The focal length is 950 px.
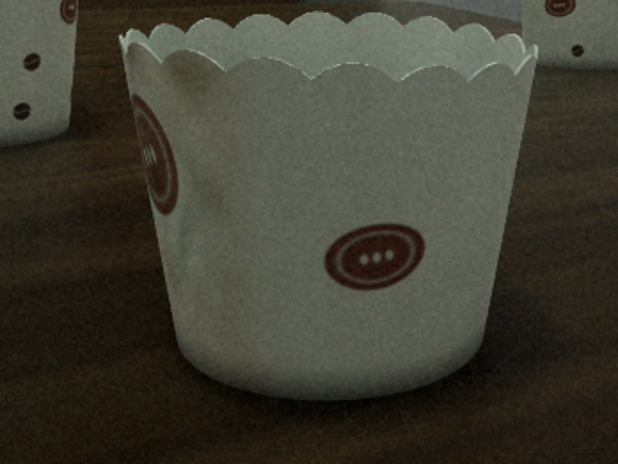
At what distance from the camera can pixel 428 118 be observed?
0.378 feet

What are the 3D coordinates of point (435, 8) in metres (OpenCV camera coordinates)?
(0.081, -0.143, 0.590)

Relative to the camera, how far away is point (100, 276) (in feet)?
0.572

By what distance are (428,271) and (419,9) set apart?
1.572 feet

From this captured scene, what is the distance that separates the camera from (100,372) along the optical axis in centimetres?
14.1

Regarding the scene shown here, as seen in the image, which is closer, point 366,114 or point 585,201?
point 366,114

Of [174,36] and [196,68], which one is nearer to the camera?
[196,68]

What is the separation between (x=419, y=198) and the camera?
0.394 feet

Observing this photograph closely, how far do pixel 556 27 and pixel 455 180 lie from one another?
276mm

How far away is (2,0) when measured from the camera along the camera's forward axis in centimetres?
24.3

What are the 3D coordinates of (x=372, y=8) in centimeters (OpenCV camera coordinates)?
(4.0, -14.1, 58.7)

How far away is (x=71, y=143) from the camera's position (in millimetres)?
265

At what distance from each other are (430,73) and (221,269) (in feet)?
0.125

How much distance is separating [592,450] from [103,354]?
2.81 inches

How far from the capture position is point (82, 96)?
324 mm

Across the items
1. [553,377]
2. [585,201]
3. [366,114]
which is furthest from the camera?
[585,201]

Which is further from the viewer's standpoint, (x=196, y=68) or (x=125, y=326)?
(x=125, y=326)

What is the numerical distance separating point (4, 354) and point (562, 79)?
265mm

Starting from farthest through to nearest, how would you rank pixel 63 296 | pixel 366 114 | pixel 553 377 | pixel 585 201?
pixel 585 201 > pixel 63 296 > pixel 553 377 > pixel 366 114

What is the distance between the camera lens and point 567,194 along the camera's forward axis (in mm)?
217

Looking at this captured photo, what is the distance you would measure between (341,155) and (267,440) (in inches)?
1.46

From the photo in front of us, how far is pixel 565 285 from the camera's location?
0.167 meters

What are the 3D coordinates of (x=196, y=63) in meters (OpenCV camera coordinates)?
(-0.014, -0.020, 0.115)
